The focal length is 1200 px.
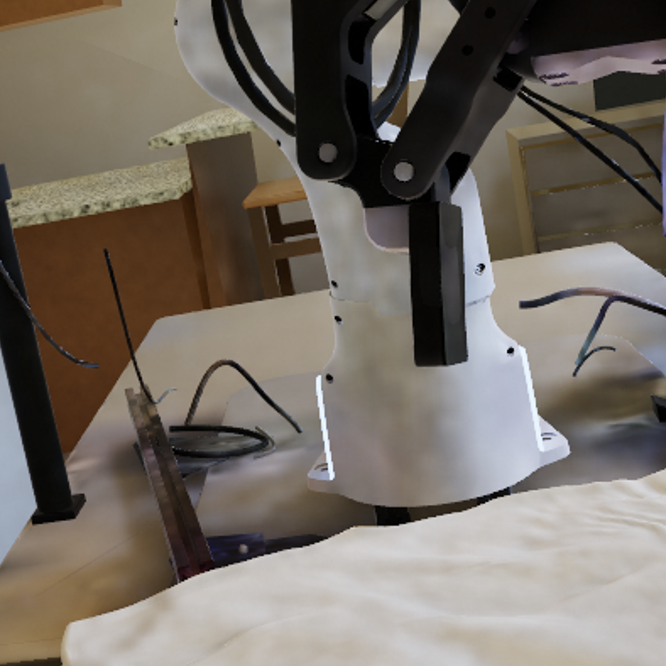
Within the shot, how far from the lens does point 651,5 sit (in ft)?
0.853

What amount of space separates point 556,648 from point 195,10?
0.523 meters

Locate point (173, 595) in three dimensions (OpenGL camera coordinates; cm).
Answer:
(-6.3, -10.3, -46.8)

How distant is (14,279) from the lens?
99.0 cm

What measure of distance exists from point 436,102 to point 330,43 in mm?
30

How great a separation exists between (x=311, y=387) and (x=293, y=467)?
0.221m

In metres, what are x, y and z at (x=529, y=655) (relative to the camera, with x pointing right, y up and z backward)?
(0.061, -0.101, -0.385)

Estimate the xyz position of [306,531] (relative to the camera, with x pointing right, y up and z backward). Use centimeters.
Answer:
(-2.0, -14.8, -89.6)

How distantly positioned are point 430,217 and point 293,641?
0.196 metres

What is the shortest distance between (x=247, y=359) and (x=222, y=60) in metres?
0.740

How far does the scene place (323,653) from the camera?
40.7cm

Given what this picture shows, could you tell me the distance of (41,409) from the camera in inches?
40.03

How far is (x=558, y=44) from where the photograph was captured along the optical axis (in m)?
0.267

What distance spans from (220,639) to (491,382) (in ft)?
1.426

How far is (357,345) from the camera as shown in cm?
82.3

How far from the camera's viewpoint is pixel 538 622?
15.67 inches

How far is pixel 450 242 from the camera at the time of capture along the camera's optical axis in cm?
28.7

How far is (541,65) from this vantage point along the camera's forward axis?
0.883 feet
